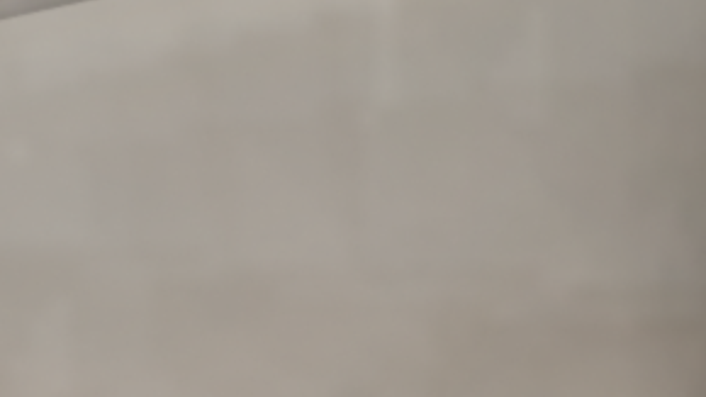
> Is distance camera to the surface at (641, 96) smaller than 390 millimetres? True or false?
false
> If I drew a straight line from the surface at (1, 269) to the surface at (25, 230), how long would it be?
13 millimetres
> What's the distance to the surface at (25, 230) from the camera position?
779 millimetres
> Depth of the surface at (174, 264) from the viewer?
798 millimetres
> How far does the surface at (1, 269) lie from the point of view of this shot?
785 millimetres
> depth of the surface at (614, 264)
838 millimetres
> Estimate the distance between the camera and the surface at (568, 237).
827 millimetres
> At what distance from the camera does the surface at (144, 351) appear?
815 millimetres
